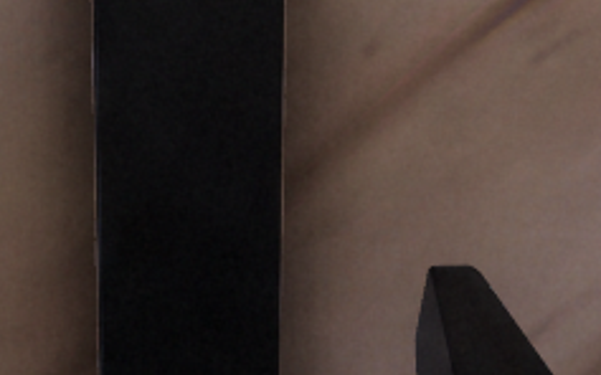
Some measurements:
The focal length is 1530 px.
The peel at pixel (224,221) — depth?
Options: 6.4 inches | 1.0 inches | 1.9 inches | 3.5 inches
6.4 inches
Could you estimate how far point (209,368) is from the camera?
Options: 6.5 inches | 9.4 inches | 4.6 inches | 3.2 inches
6.5 inches
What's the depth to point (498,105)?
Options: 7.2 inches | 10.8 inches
7.2 inches
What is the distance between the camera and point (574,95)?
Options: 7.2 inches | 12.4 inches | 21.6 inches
7.2 inches
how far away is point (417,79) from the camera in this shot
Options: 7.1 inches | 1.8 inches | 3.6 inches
7.1 inches
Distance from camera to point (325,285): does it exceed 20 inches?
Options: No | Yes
No
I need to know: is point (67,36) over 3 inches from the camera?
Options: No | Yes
Yes
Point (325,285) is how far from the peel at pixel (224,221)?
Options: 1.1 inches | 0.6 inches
1.1 inches
